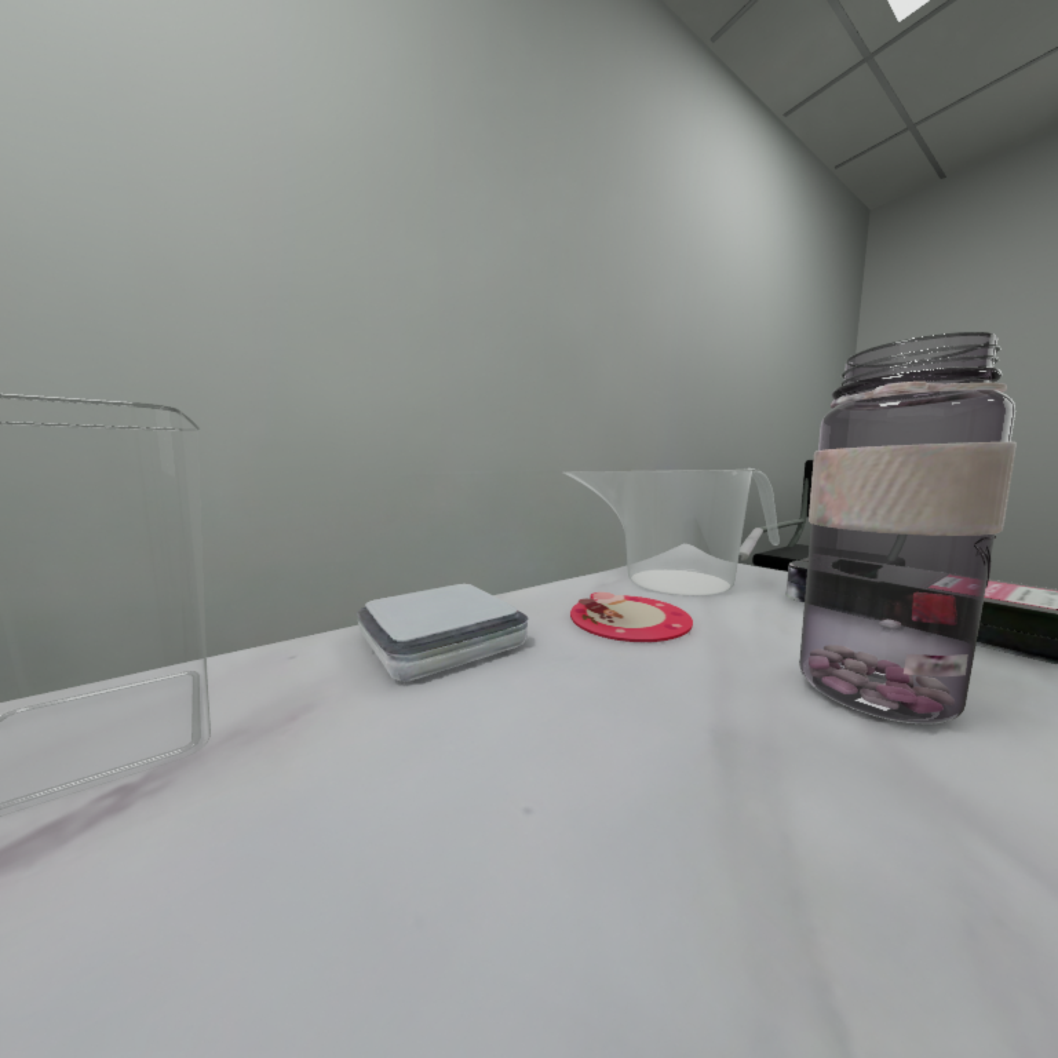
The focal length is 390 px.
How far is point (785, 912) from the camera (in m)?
0.126
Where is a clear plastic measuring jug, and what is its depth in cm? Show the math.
Location: (689, 551)
Opposite edges: (670, 469), (672, 593)
Size in the image = sqrt((672 - 670)^2 + (593 - 469)^2) = 124 px
Real size: about 13.8 cm
Distance from the camera = focal length * real size / size in the image = 390 * 13.8 / 124 = 43.4 cm
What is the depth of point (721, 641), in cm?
32.5
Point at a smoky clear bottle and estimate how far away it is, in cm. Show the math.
Location: (916, 615)
Opposite edges: (874, 716), (933, 334)
Size in the image = sqrt((933 - 874)^2 + (716 - 334)^2) = 387 px
Real size: about 19.9 cm
Distance from the camera = focal length * real size / size in the image = 390 * 19.9 / 387 = 20.1 cm
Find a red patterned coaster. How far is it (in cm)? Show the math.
Location: (642, 617)
Opposite edges: (570, 611), (692, 627)
Size in the image = sqrt((692 - 570)^2 + (627 - 611)^2) = 123 px
Real size: about 11.2 cm
Distance from the camera = focal length * real size / size in the image = 390 * 11.2 / 123 = 35.5 cm
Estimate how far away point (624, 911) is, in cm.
12.7
